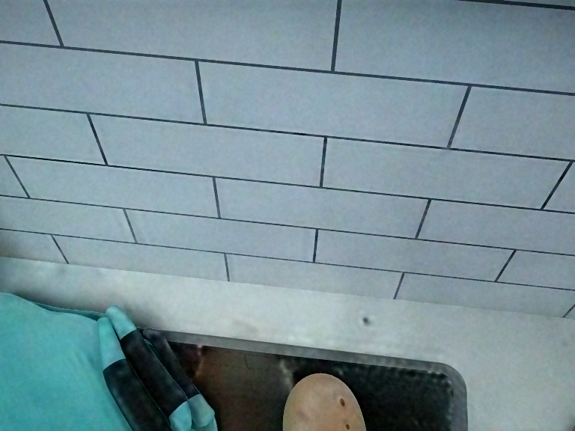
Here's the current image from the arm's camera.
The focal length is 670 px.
**Question:** Estimate the true distance between the spot at pixel [524, 307] and the spot at pixel [148, 289]. Measure in millimeters.
**Answer:** 220

**Question:** Estimate the true distance between the spot at pixel [279, 132] and the spot at pixel [3, 313]. Measure in millimeters.
**Answer:** 199

**Question:** Estimate the true distance between the spot at pixel [180, 231] and the spot at pixel [409, 117]. Measure in millimeters.
**Answer:** 150

**Question:** Tell me the distance between the camera and the spot at pixel [148, 289]. Measure in millimeters.
**Answer:** 399

